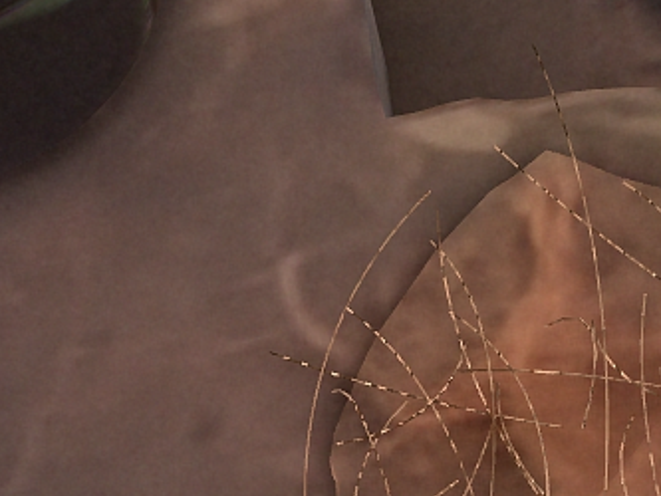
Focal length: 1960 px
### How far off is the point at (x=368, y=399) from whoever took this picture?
77.3 cm.

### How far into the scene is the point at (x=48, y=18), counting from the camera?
73.9 cm.

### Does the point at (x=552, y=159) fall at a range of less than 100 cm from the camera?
Yes.

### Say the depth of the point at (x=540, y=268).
77.9 cm.

